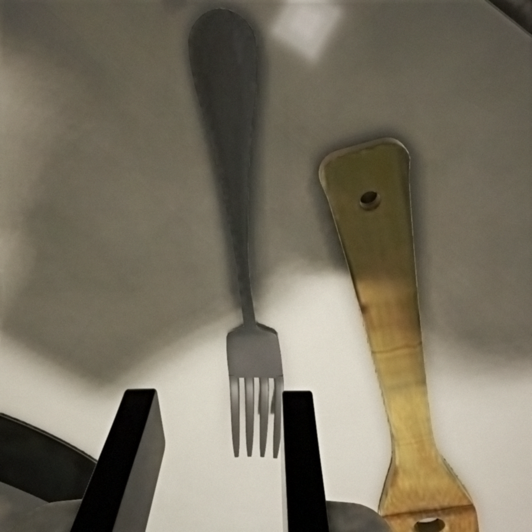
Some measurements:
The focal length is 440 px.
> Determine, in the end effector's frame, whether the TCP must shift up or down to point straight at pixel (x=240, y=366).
Down
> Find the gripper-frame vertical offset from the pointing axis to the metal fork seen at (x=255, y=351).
Down 5.1 centimetres
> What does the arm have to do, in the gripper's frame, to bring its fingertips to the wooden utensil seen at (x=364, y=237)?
Right 4.9 centimetres, up 1.2 centimetres and forward 7.6 centimetres
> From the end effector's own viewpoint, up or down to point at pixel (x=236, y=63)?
Up
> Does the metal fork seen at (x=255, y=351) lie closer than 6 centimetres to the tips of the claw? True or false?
False
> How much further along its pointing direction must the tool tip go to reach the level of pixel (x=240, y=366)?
8.5 centimetres
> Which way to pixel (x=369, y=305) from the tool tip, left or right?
Right
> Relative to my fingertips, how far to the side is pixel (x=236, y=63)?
Right 0.2 centimetres
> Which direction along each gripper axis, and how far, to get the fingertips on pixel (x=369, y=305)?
Right 5.5 centimetres, down 2.0 centimetres and forward 7.7 centimetres
